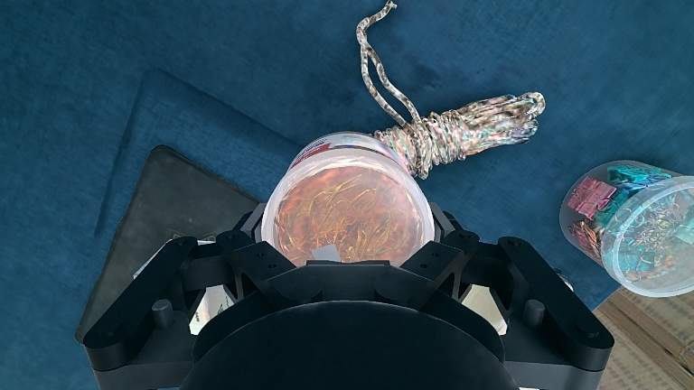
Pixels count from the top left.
Query: Where along the depth axis is pixel (x=625, y=333), counting from the camera?
Result: About 748 mm
Query: Where along the depth axis is the coiled rope at (x=415, y=147), counting from the camera?
Result: About 253 mm
Query: Where along the depth axis is pixel (x=175, y=366), counting from the camera?
Result: About 84 mm
Query: Where along the depth axis is pixel (x=214, y=323), counting from the camera?
Result: About 88 mm
Query: Where along the depth axis is pixel (x=533, y=130), counting from the camera?
Result: About 243 mm
Query: Where along the depth axis is pixel (x=196, y=343), counting from the camera?
Result: About 84 mm
